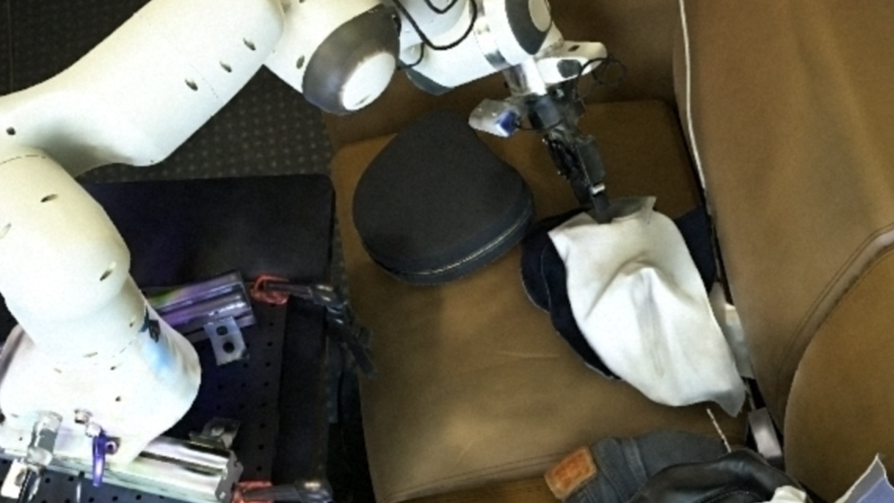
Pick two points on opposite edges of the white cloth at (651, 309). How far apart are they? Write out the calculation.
True size ≈ 30.4 cm
Endpoints: (586, 212), (712, 400)
Apparent size = √((712 − 586)² + (400 − 212)²) = 226 px
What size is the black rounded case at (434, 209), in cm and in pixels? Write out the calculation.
True size ≈ 21.8 cm
Endpoints: (379, 265), (493, 152)
Apparent size = √((493 − 379)² + (265 − 152)²) = 161 px
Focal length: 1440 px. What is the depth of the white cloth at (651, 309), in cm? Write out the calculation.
Depth = focal length × true size / apparent size = 1440 × 30.4 / 226 = 193.7 cm
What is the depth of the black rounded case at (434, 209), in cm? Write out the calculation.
Depth = focal length × true size / apparent size = 1440 × 21.8 / 161 = 195.0 cm
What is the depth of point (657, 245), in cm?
190.0
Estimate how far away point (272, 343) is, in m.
1.621
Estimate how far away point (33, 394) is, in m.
1.458
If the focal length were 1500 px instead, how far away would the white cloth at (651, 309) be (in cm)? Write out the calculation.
Depth = focal length × true size / apparent size = 1500 × 30.4 / 226 = 201.8 cm
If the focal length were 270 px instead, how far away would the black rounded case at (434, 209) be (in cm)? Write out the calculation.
Depth = focal length × true size / apparent size = 270 × 21.8 / 161 = 36.6 cm
